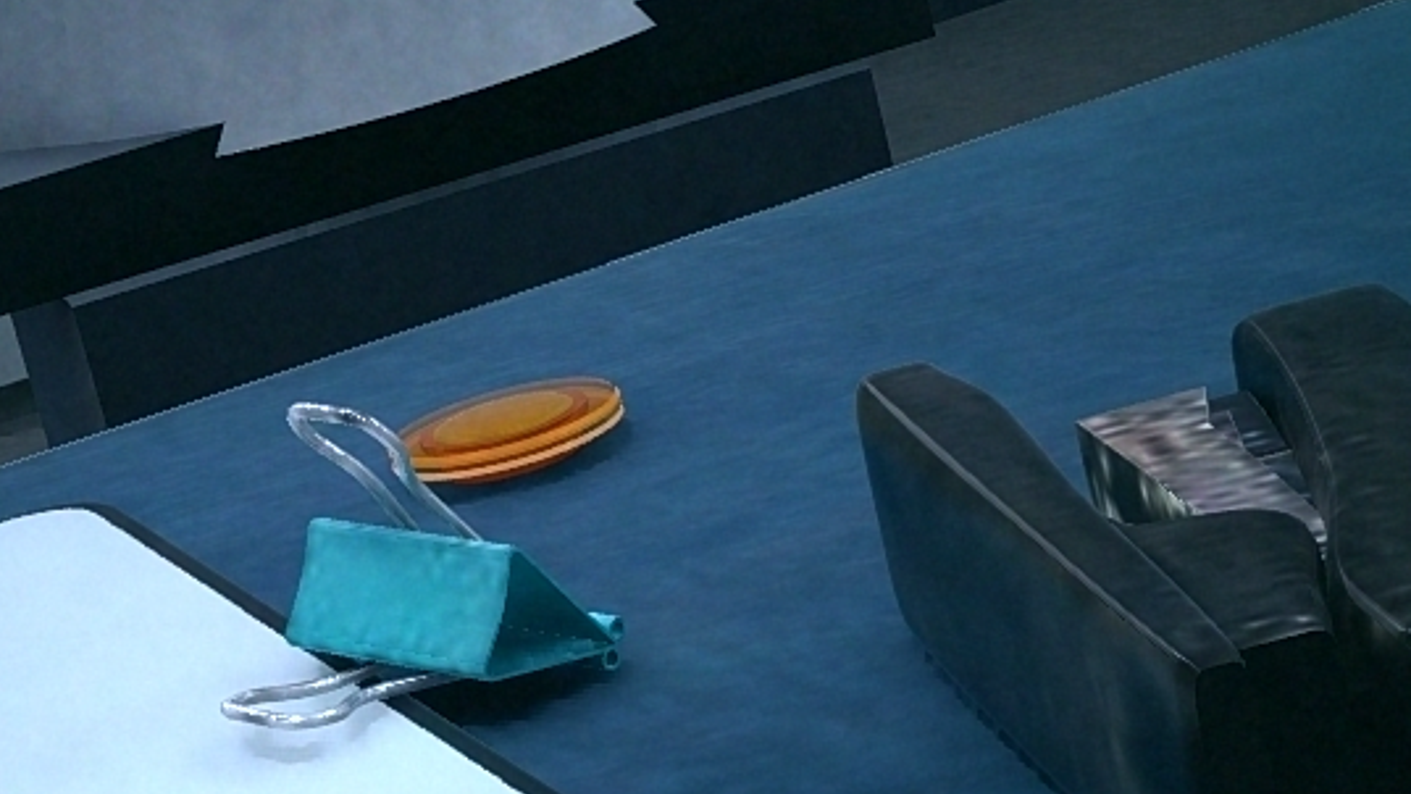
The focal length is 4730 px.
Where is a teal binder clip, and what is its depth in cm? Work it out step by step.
Position in the image: (366, 613)
Edges: (302, 567), (622, 641)
Span in pixels = sqrt((622 - 302)^2 + (641 - 567)^2) = 328 px
Real span: about 3.7 cm
Distance from the camera = focal length * real span / span in pixels = 4730 * 3.7 / 328 = 53.4 cm
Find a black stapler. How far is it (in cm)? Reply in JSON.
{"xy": [1236, 535], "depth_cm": 41.1}
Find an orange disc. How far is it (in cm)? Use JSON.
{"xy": [587, 406], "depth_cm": 59.2}
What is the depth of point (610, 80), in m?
0.795
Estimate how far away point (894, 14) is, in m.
0.805
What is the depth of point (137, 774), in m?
0.497
